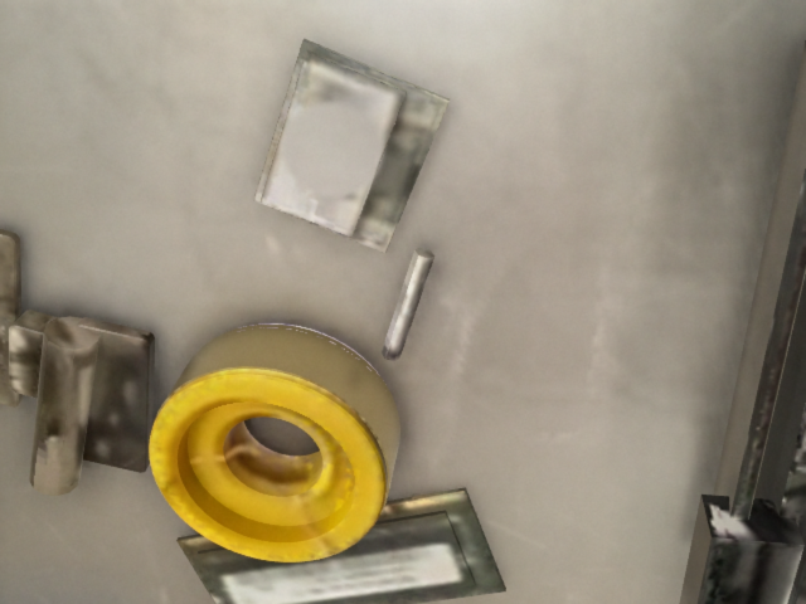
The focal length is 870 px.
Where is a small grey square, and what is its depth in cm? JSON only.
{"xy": [334, 125], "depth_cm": 13.8}
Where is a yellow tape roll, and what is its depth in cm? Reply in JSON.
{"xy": [222, 503], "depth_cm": 16.8}
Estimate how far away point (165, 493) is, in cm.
16.3
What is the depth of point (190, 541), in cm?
19.2
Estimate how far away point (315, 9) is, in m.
0.13
